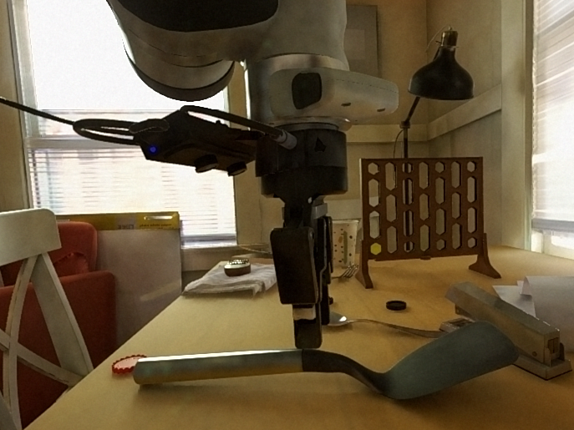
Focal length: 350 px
In this image, the depth of the black spatula at [442, 360] is roughly 27.6 centimetres.
Comparing the white cloth at [261, 274] and the silver spoon at [432, 334], the more distant object is the white cloth.
The Euclidean distance from the brown game rack at [481, 236] to the black spatula at [442, 360] measures 48.0 centimetres.
Given the brown game rack at [481, 236] and point [540, 405], the farther one from the lens is the brown game rack at [481, 236].
The white cloth at [261, 274] and the silver spoon at [432, 334] sit about 37.6 centimetres from each other.
Point [499, 66] and point [540, 405] are 120.7 centimetres apart.
Point [490, 316] sits 33.2 centimetres from the camera.
